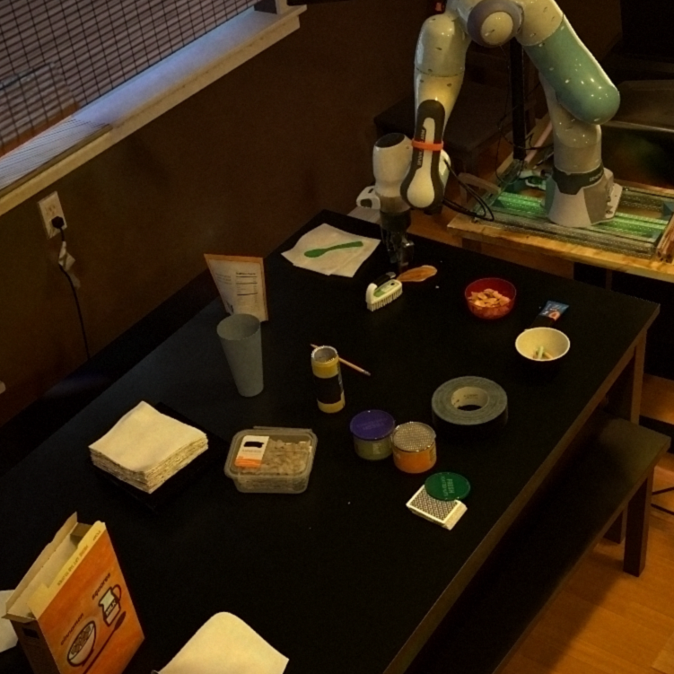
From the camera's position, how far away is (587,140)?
2602 mm

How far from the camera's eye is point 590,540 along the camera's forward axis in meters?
2.42

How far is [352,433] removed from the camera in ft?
7.39

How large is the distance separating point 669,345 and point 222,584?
5.688ft

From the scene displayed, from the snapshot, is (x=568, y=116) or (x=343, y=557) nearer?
(x=343, y=557)

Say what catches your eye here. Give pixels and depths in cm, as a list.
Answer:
- grey tape roll (496, 420): 227.1 cm
- white scrub brush (379, 298): 266.4 cm
- orange cereal box (92, 616): 180.8 cm
- snack bar packet (547, 314): 256.8 cm

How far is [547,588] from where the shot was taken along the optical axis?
2332 millimetres

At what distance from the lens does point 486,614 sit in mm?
2296

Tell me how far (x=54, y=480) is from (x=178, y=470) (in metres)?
0.28

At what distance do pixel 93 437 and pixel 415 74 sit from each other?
1051mm

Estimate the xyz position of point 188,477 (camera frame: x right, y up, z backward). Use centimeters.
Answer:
(-29.4, -27.8, -223.5)

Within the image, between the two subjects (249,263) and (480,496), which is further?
(249,263)

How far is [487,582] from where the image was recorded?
2359mm

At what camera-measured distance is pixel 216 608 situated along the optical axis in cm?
201.4

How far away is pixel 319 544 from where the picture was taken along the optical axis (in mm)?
2109

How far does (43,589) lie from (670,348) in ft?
7.02

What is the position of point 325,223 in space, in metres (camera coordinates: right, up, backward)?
(-0.031, 0.305, -3.010)

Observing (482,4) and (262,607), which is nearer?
(262,607)
